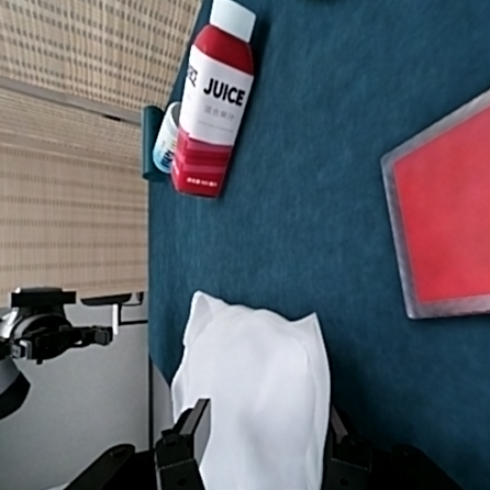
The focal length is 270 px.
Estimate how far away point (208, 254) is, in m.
0.400
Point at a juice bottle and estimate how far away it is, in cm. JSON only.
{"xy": [203, 159], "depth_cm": 31.2}
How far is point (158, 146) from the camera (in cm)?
45.9
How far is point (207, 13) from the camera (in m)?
0.409
